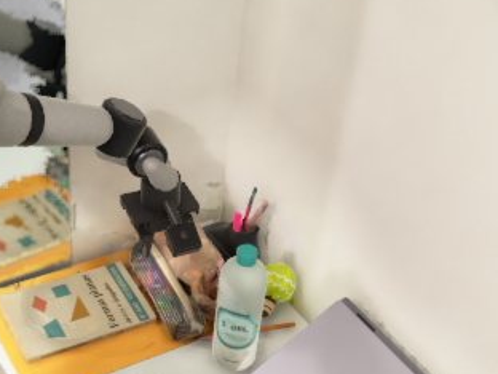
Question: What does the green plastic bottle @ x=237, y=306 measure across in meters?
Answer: 0.07

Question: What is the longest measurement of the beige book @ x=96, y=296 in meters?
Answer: 0.21

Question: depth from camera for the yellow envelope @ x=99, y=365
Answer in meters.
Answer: 1.39

